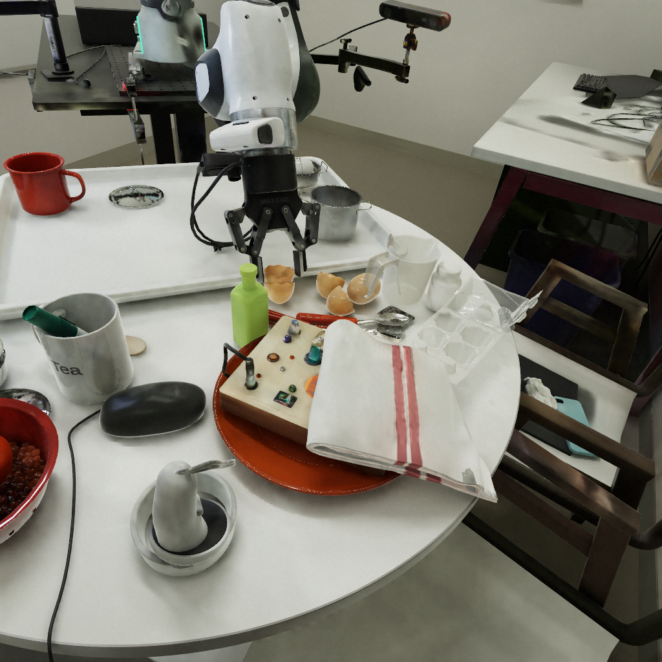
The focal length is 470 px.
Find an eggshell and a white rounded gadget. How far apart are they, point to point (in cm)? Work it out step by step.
Eggshell: at (286, 274), depth ≈ 72.2 cm
White rounded gadget: at (182, 543), depth ≈ 37.4 cm
Difference across the image ≈ 25.9 cm
Depth difference = 72.2 − 37.4 = 34.8 cm
Total distance = √(difference across the image² + depth difference²) = √(25.9² + 34.8²) = 43.4 cm
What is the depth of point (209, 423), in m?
0.534
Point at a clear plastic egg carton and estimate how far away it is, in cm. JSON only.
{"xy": [456, 326], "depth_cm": 67.5}
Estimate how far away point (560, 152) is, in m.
1.405
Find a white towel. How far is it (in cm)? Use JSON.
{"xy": [405, 412], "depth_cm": 48.6}
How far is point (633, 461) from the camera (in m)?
0.741
